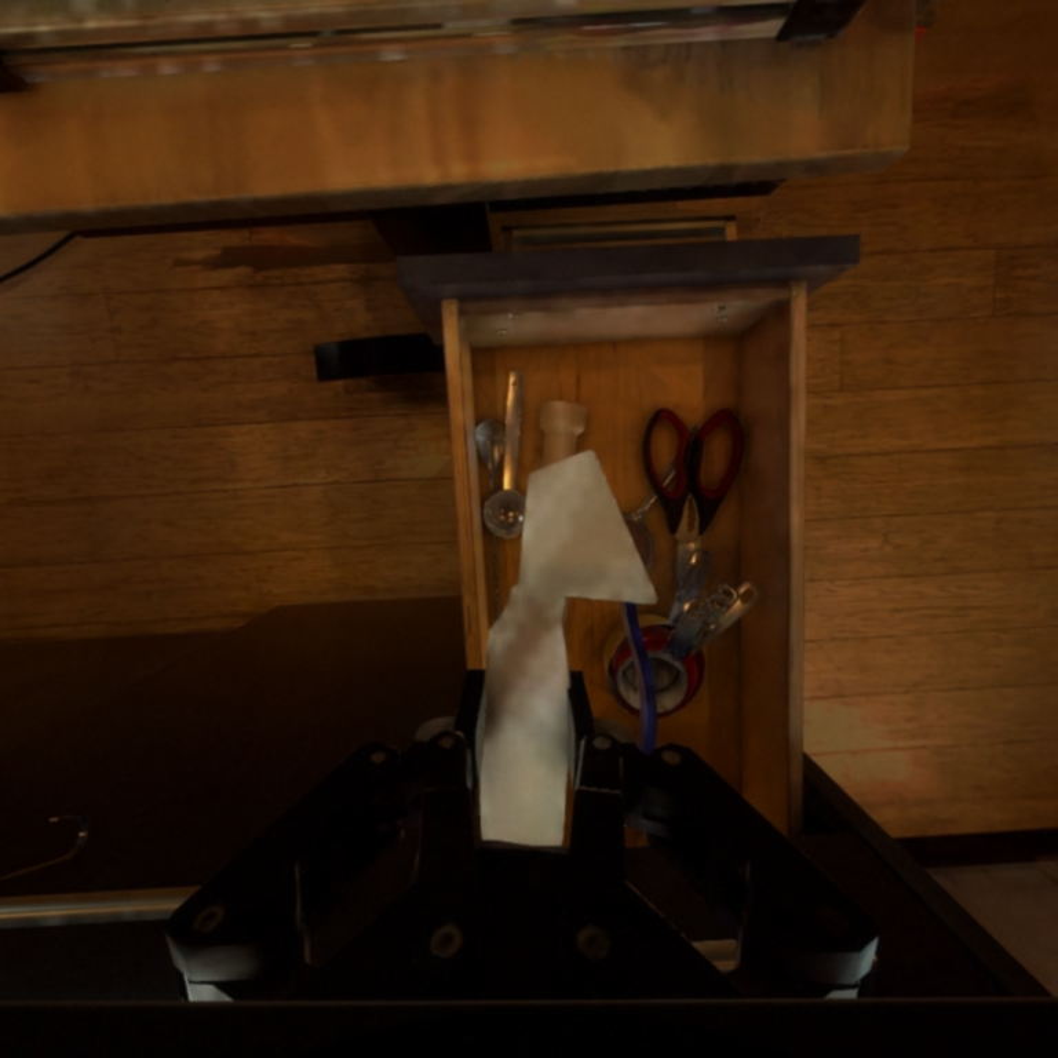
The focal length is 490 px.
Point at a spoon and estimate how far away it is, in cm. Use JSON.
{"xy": [489, 436], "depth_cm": 44.7}
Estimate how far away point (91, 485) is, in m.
1.04
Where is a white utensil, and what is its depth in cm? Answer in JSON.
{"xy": [590, 536], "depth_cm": 17.5}
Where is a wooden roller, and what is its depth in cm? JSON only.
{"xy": [555, 429], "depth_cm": 41.8}
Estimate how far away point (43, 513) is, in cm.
104.8
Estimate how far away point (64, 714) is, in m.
0.65
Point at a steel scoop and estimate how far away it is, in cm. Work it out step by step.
Location: (503, 510)
Edges: (501, 537), (518, 372)
Size in the image = sqrt((518 - 501)^2 + (537 - 372)^2) = 166 px
True size: about 15.0 cm
Depth = focal length * true size / size in the image = 490 * 15.0 / 166 = 44.3 cm
